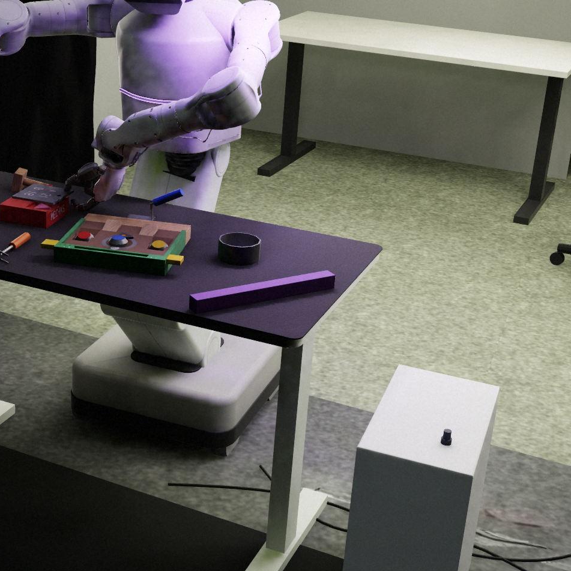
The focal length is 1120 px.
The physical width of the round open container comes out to 0.3 feet.
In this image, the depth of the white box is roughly 7.7 feet.
